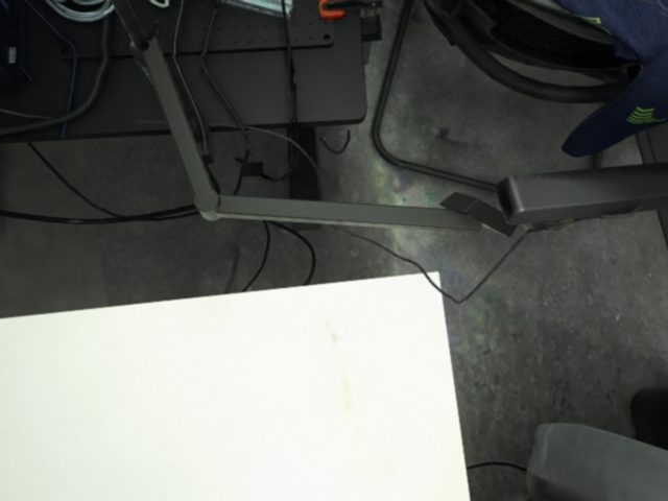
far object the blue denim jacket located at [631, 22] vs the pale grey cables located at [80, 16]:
the pale grey cables
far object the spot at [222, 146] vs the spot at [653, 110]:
the spot at [222, 146]
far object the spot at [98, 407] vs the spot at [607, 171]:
the spot at [98, 407]
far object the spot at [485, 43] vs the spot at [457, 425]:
the spot at [485, 43]
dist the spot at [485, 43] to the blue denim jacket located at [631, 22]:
0.510 m
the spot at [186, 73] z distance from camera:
1.121 m
